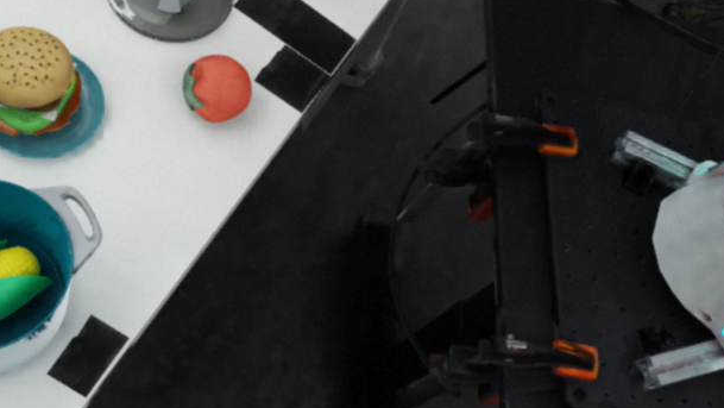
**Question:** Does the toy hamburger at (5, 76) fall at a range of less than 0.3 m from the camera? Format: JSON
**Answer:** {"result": false}

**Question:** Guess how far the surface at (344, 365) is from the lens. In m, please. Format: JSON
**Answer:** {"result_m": 1.45}

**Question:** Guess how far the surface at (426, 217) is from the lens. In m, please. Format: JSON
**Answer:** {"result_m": 1.61}

